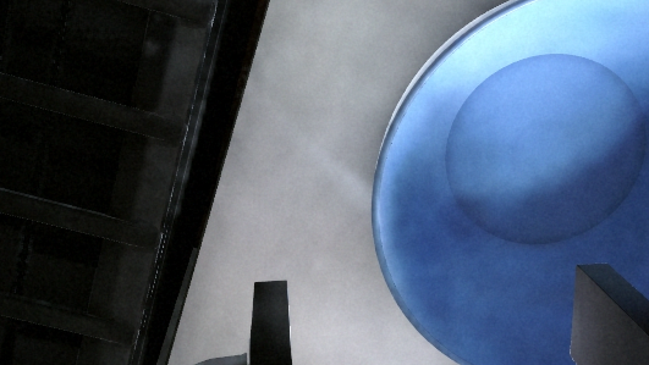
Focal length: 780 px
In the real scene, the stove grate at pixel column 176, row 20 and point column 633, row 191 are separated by 22.2 cm, point to point.
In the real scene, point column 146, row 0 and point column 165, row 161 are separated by 6.7 cm, point to point.
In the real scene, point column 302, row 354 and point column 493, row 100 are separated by 16.0 cm, point to point.
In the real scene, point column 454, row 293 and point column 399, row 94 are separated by 9.4 cm, point to point.
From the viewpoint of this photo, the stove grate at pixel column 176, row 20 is 30.7 cm away.
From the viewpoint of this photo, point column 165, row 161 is 32.6 cm away.
